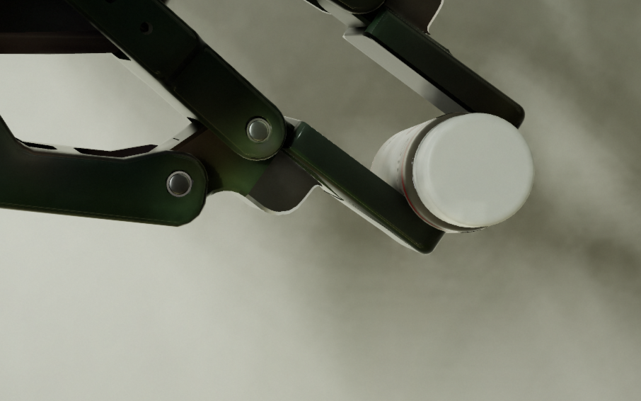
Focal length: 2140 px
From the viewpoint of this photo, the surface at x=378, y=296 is five hundred seventy-seven millimetres away.
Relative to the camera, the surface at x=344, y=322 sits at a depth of five hundred seventy-seven millimetres.
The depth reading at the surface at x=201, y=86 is four hundred fifteen millimetres.
